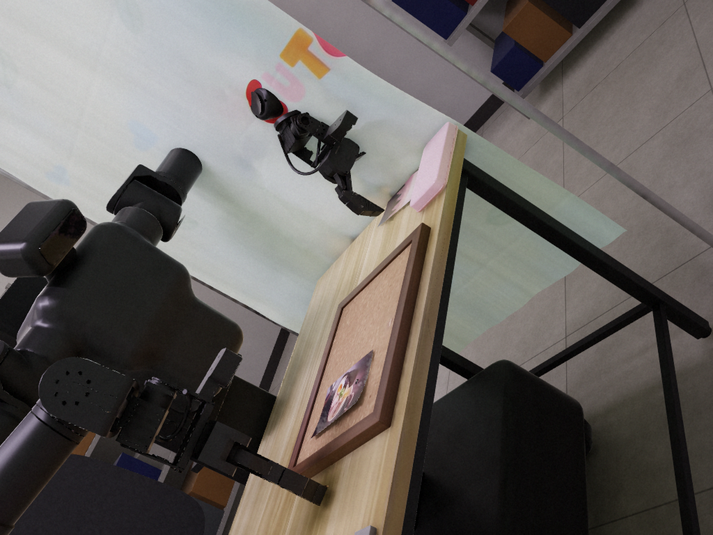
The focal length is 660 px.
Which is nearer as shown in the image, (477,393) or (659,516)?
(659,516)

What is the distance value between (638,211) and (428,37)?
1.022 m

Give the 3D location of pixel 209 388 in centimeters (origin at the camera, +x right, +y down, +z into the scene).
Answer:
(-20.0, 16.5, 89.6)

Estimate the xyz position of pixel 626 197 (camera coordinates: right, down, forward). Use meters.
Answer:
(0.836, -0.217, 2.035)

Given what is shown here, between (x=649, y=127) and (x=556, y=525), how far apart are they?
1377 mm

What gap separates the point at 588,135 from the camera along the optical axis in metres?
2.470

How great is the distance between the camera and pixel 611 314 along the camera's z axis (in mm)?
1802

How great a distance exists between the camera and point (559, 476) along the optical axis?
139.6 cm

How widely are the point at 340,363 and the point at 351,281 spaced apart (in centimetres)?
30.9

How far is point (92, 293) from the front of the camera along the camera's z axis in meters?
1.155

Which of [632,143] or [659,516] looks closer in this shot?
[659,516]

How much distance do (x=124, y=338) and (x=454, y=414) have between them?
0.835 m

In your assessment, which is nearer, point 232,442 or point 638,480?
point 232,442

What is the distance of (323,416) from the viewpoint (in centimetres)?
105.8

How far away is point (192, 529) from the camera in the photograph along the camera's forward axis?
2092 mm

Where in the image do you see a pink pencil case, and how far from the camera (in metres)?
(438, 152), 1.239 metres

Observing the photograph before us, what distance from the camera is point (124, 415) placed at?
0.848 metres

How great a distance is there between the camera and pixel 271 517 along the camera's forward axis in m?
1.082
